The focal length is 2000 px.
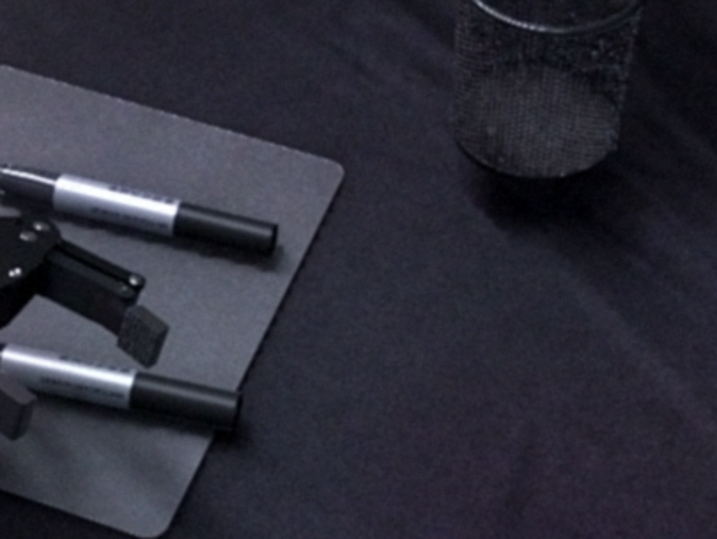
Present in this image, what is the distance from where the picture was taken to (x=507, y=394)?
887 mm

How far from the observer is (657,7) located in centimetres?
106.6

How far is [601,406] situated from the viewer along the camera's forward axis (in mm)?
885

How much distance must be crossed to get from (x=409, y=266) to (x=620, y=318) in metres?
0.101

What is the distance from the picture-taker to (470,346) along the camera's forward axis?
90.5 cm

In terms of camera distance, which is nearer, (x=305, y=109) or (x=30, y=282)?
(x=30, y=282)

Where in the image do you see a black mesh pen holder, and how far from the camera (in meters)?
[535,139], 0.906 meters

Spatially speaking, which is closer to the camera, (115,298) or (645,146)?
(115,298)

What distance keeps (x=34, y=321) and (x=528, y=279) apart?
0.229 meters

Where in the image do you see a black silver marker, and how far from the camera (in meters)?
(174,222), 0.922 meters

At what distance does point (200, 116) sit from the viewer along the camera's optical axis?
3.267 ft

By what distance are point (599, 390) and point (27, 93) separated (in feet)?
1.066

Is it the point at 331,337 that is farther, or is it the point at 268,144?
the point at 268,144

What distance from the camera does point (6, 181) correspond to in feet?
3.070

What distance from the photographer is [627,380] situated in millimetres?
896

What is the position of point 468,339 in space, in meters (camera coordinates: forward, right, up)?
(0.907, 0.050, -0.032)

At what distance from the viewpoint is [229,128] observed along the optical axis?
39.01 inches

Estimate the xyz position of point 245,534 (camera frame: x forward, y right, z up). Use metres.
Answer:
(0.832, -0.047, -0.110)

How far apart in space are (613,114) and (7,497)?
12.68 inches
